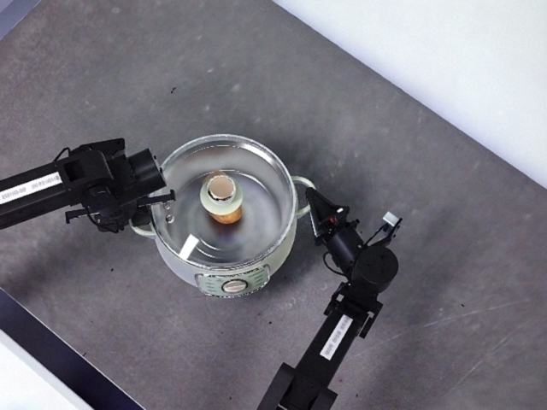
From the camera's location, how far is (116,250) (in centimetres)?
156.1

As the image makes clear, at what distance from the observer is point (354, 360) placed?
149.8 centimetres

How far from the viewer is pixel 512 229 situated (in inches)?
62.25

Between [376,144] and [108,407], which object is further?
[108,407]

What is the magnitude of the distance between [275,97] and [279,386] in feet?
2.259

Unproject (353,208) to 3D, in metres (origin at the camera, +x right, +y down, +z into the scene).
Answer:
(0.147, 0.007, 1.592)

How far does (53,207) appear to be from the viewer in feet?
3.814

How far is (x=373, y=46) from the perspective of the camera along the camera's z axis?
1.625 m

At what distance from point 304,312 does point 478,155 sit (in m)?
0.448

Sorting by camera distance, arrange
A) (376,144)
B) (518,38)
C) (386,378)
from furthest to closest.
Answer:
(376,144)
(386,378)
(518,38)

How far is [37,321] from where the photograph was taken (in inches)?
89.55

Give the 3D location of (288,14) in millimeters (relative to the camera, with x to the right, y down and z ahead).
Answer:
(30, -381, 1730)

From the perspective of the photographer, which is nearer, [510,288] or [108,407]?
[510,288]

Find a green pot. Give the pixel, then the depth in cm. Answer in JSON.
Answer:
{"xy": [233, 284], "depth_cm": 139.6}

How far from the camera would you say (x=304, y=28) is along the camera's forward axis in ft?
5.643

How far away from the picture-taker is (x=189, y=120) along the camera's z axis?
1.650 meters

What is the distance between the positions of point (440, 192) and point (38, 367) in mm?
786

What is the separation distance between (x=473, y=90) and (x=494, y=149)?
15.9cm
